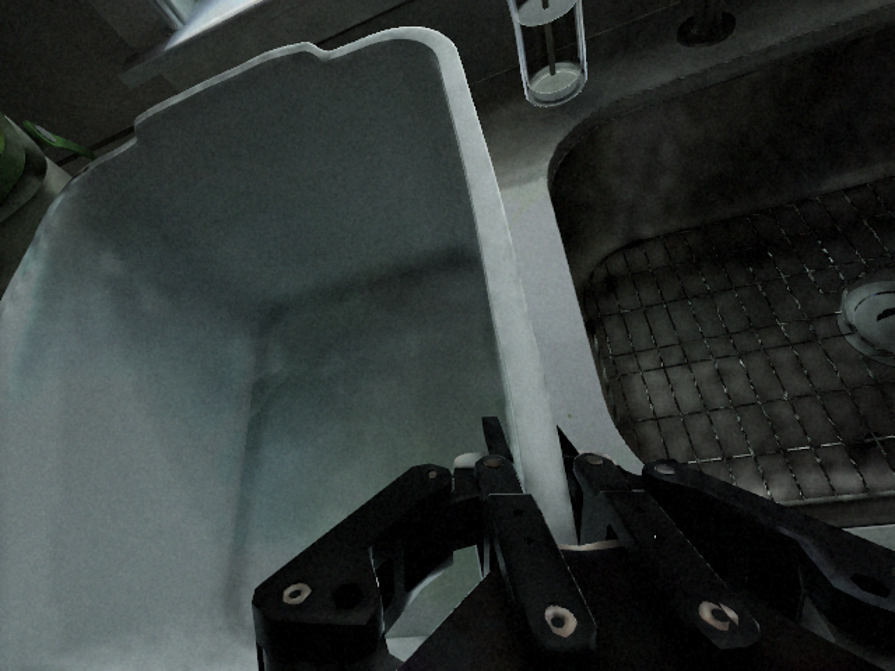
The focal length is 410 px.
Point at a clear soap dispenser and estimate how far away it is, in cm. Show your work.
Pixel: (560, 25)
Opposite edges: (519, 54), (585, 48)
Size in pixels = √((585 - 519)² + (54 - 48)²) = 66 px
Physical size ≈ 6.6 cm
Depth = focal length · physical size / size in pixels = 410 · 6.6 / 66 = 41.0 cm
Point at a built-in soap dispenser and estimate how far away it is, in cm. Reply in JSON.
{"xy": [715, 27], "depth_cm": 40.9}
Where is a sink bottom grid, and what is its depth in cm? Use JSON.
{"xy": [873, 439], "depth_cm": 40.9}
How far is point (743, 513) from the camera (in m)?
0.097
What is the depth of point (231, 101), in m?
0.265
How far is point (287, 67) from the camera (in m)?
0.251
